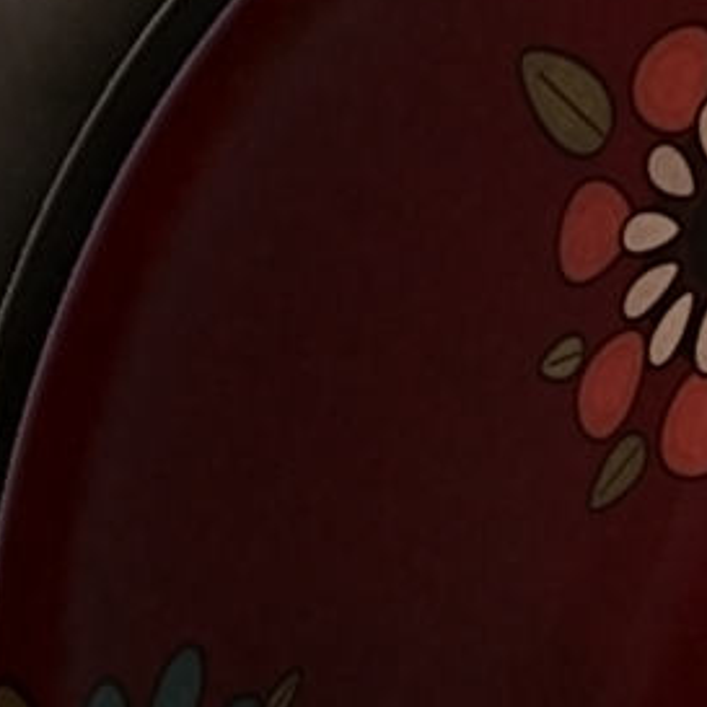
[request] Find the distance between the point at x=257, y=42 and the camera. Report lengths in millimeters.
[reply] ~162 millimeters
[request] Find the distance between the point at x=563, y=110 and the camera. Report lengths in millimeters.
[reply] ~215 millimeters
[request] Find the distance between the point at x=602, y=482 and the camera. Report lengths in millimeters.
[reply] ~244 millimeters
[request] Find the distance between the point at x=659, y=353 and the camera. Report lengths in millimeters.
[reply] ~246 millimeters
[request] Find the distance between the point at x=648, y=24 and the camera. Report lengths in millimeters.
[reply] ~218 millimeters
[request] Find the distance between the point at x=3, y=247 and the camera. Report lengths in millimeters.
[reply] ~163 millimeters
